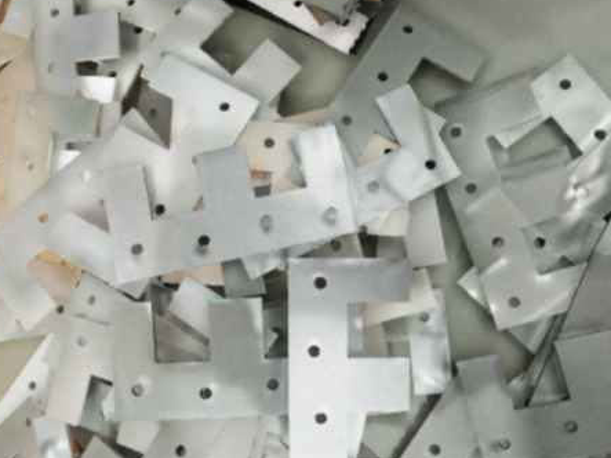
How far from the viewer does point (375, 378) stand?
11.9 cm

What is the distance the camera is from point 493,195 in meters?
0.14

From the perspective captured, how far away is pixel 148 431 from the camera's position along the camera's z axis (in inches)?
5.42

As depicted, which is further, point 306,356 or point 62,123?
point 62,123

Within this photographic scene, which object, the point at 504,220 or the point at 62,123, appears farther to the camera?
the point at 62,123

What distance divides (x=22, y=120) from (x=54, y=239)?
0.264 ft

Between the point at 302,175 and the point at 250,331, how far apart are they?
2.78 inches

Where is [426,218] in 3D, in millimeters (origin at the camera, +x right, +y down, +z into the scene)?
(57, -4, 143)

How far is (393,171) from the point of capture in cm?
14.0

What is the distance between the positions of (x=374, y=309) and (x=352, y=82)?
0.10 metres

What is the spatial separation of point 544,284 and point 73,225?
20.5 cm

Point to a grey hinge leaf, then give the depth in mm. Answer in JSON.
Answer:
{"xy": [381, 384], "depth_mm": 118}

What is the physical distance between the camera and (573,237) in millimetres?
128

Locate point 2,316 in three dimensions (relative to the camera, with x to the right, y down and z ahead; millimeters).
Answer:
(-172, 52, 195)

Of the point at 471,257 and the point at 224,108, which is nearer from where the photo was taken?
the point at 471,257

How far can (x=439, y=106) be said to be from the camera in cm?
15.6

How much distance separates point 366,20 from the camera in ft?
0.56

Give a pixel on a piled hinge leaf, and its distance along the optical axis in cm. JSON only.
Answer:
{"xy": [80, 371], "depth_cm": 15.1}

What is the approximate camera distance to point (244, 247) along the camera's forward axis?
13.5 centimetres
